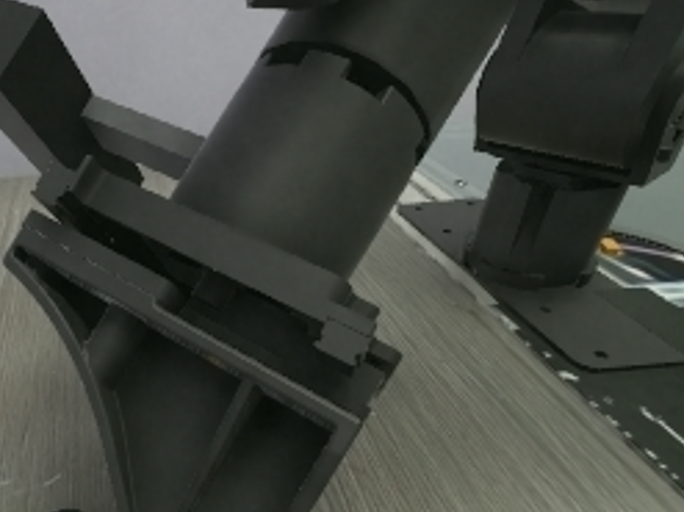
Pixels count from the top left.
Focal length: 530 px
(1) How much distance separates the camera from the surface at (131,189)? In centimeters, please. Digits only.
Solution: 12.7
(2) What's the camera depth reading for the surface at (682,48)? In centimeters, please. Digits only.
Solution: 30.7
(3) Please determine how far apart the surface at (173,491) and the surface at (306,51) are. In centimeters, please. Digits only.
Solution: 12.0
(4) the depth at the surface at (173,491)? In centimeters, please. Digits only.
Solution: 11.9
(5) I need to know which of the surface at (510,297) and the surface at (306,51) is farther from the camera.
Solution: surface at (510,297)
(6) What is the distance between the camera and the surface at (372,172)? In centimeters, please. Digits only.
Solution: 15.1
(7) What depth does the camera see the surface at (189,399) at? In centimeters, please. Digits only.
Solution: 12.7
